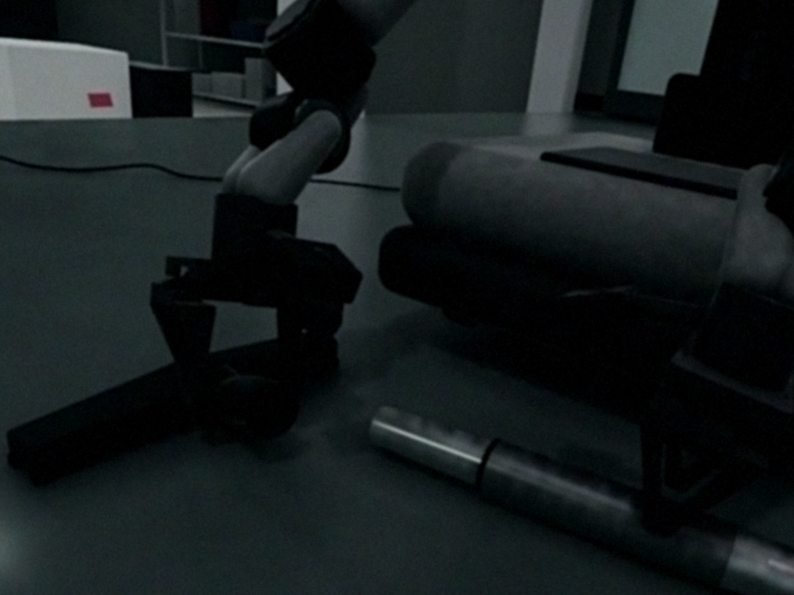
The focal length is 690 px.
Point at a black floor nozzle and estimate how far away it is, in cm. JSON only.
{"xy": [149, 415], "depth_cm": 48.1}
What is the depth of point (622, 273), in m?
0.559
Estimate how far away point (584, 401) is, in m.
0.639
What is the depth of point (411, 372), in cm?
65.0
